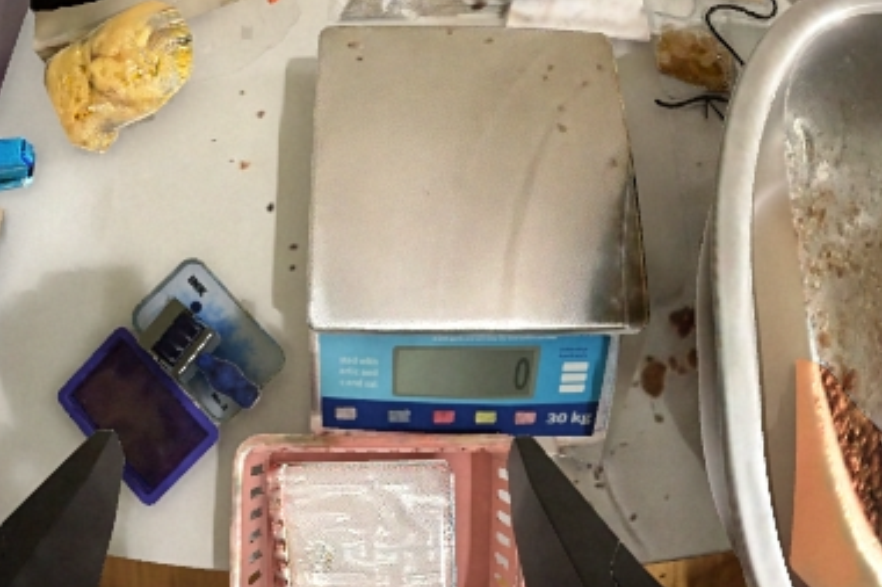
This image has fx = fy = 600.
[INFO] lateral correction for the stamp @ 161,342: left
[INFO] lateral correction for the digital scale @ 409,307: right
[INFO] lateral correction for the spot at 497,209: right
[INFO] depth of the stamp @ 161,342: 0.382 m
